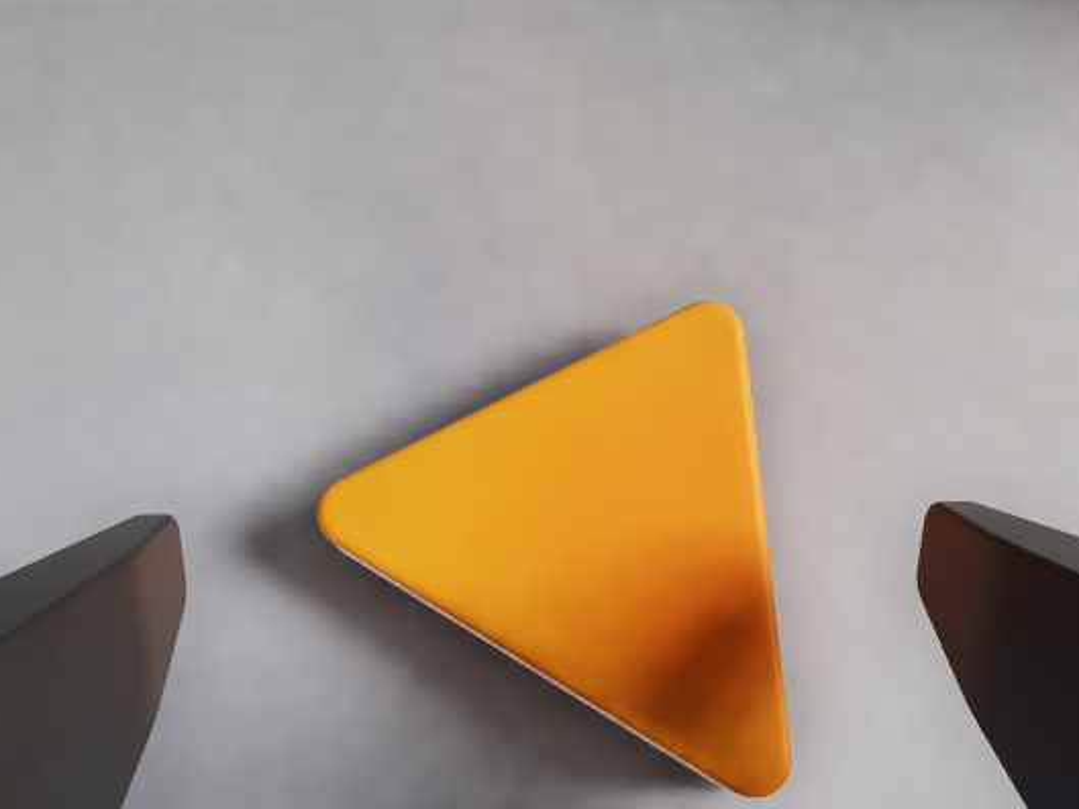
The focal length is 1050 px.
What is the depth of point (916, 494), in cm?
13.8
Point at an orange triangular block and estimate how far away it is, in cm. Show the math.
Location: (525, 498)
Opposite edges: (514, 392), (705, 778)
Size in the image = √((705 − 514)² + (778 − 392)²) = 431 px
True size ≈ 5.0 cm
Depth = focal length × true size / size in the image = 1050 × 5.0 / 431 = 12.2 cm
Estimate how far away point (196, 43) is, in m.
0.163
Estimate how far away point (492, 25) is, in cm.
16.1
